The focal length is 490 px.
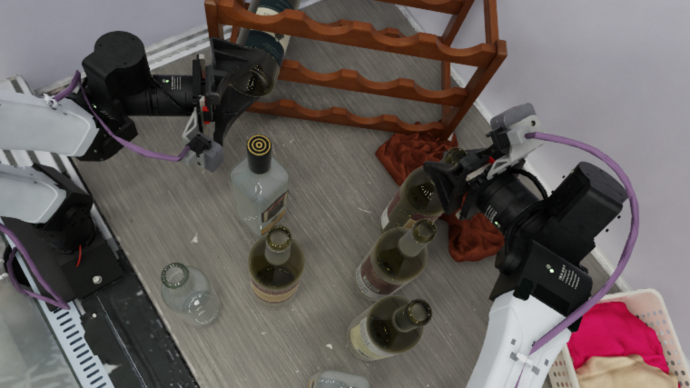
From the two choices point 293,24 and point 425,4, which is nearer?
point 293,24

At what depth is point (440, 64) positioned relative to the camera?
102.2 cm

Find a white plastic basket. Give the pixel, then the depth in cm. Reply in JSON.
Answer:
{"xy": [645, 305], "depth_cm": 83.2}

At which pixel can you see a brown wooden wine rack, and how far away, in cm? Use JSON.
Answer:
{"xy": [442, 49], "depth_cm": 72.0}

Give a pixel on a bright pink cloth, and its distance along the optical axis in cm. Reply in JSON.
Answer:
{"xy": [602, 333], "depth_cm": 79.0}

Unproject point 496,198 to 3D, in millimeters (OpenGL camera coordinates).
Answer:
(170, -5, -541)

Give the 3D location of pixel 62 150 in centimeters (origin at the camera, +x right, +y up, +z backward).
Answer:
(-33.1, 5.1, -58.1)

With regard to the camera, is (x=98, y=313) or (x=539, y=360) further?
(x=98, y=313)

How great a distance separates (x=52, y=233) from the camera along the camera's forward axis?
2.265 ft

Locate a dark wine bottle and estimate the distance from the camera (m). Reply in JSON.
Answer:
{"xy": [389, 329], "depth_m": 0.591}

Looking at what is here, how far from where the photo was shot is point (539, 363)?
411 mm

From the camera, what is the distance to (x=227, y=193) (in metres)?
0.85

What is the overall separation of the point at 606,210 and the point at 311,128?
0.58m

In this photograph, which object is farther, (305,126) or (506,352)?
(305,126)

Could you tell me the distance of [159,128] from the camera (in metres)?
0.87

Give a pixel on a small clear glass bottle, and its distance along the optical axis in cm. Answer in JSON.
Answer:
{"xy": [194, 294], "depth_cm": 58.3}

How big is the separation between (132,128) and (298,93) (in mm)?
362

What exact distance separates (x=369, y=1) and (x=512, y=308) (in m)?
0.82

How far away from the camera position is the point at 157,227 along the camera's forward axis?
2.653 feet

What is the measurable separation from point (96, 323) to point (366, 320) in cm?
41.5

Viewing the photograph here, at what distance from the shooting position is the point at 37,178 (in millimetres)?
609

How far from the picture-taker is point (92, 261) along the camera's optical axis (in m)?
0.75
